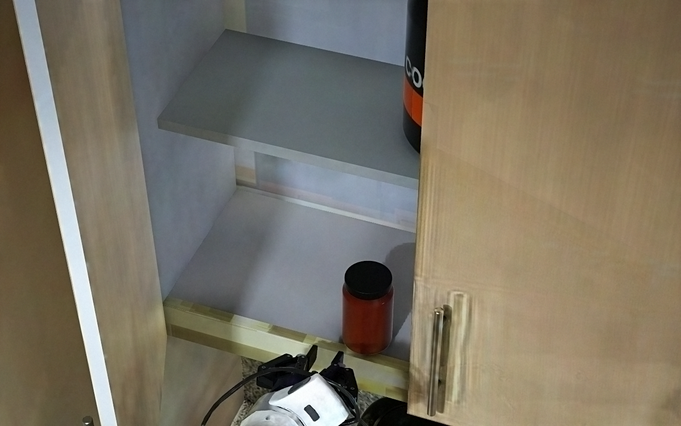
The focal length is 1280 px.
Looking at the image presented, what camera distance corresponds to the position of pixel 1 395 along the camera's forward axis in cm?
153.7

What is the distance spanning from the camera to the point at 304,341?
1845 millimetres

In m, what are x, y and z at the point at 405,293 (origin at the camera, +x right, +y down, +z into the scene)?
(0.096, 0.119, 1.916)

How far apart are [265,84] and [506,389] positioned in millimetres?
531

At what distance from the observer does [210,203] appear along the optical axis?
1993 millimetres

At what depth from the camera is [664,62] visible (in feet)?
4.301

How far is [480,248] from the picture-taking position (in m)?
1.573

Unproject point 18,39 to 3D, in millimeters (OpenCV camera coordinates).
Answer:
(-347, -187, 1386)

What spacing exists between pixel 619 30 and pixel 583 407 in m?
0.587

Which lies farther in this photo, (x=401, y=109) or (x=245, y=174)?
(x=245, y=174)

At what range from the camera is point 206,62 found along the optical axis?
1.817 metres

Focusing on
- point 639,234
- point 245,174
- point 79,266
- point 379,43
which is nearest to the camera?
point 79,266

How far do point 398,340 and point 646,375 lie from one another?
38.2cm

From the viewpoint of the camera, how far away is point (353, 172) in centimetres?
165.9

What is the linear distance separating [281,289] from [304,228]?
136 mm

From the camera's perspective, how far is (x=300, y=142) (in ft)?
5.522

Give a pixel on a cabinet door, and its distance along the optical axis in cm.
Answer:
(86,73), 129.9 cm

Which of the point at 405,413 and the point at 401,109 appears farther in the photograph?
the point at 405,413
